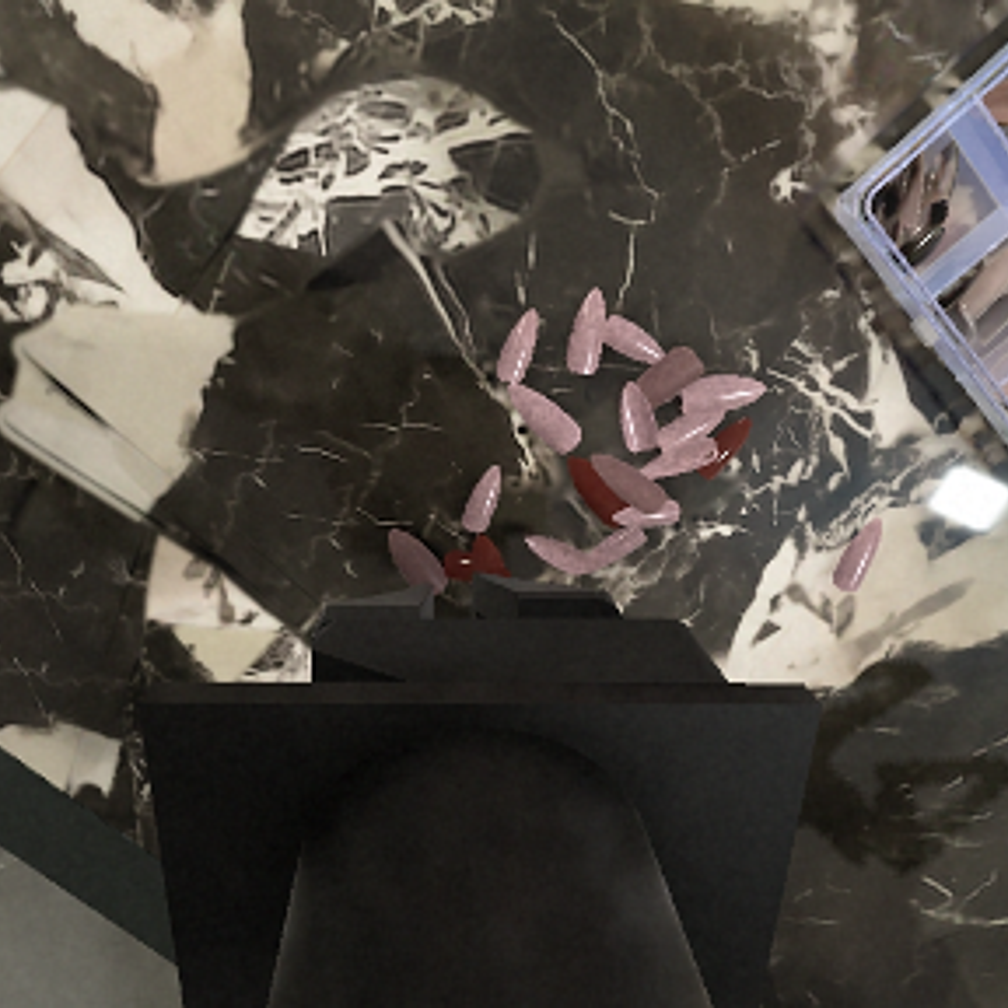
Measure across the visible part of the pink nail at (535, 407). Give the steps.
True size ≈ 2.5 cm
Edges: (513, 385), (573, 445)
Size in pixels = sqrt((573 - 513)^2 + (445 - 385)^2) = 85 px
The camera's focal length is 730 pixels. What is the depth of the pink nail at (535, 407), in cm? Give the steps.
Depth = focal length * true size / size in pixels = 730 * 2.5 / 85 = 21.5 cm
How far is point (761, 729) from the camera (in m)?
0.11
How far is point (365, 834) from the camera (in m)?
0.10
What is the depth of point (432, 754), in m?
0.10
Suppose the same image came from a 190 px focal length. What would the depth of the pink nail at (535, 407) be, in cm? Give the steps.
Depth = focal length * true size / size in pixels = 190 * 2.5 / 85 = 5.6 cm
